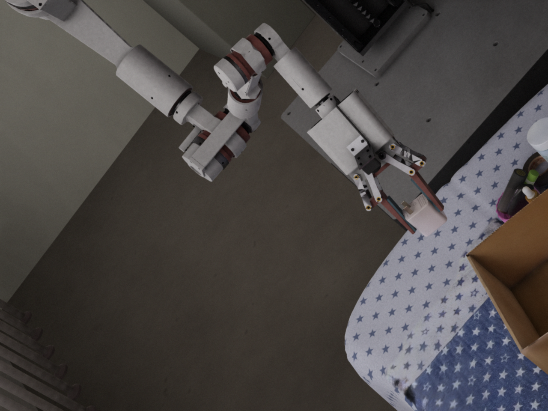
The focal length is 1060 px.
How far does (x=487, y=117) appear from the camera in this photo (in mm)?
1888

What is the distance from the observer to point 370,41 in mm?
2184

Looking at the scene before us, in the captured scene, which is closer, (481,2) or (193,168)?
(193,168)

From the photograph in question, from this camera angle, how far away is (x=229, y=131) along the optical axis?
1723 millimetres

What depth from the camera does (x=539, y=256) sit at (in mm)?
1521

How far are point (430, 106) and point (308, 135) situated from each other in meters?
0.326

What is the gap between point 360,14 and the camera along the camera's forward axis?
86.51 inches

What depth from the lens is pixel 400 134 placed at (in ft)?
6.684

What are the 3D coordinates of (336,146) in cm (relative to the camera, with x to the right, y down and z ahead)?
(8.5, -8.0, 144.1)

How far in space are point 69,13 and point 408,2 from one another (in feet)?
2.595

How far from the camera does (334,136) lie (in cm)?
143.8

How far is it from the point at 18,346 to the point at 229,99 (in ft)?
5.750

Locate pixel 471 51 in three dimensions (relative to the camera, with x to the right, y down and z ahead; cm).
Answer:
(37.6, -29.3, 202.4)

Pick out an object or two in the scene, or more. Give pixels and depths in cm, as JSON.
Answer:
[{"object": "white power adapter", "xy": [413, 212], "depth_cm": 145.1}]

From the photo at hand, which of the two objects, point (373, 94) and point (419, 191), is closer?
point (419, 191)

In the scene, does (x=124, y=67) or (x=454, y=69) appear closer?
(x=124, y=67)

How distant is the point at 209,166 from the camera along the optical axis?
1.735 metres

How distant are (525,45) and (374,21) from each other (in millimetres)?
368
